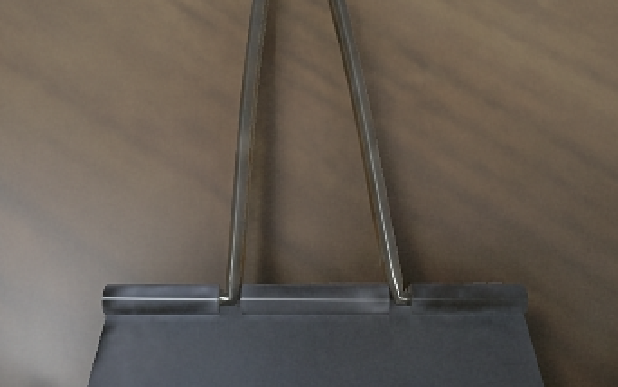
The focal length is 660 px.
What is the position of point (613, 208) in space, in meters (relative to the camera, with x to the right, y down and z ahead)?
(0.044, 0.002, 0.095)

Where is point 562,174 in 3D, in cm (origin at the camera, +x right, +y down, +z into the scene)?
(3.7, -0.3, 9.6)

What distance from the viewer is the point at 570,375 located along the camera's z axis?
8.8cm

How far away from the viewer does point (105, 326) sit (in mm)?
79

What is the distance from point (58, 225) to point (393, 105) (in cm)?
5.2

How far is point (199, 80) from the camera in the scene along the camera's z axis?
3.96 inches

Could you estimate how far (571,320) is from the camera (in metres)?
0.090

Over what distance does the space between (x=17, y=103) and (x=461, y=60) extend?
6.8 centimetres

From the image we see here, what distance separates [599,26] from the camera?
103mm

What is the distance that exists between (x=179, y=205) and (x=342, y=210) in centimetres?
2.3

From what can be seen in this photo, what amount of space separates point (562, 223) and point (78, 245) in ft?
0.225

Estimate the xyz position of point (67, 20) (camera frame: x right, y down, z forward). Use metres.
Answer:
(-0.038, -0.027, 0.103)

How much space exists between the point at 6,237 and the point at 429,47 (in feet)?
0.224

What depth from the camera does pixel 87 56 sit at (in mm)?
102

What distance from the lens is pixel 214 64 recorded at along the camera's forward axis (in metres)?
0.101

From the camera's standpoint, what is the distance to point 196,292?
79mm

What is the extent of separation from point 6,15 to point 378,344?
0.077 meters

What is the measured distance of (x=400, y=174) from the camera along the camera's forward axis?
0.096 meters
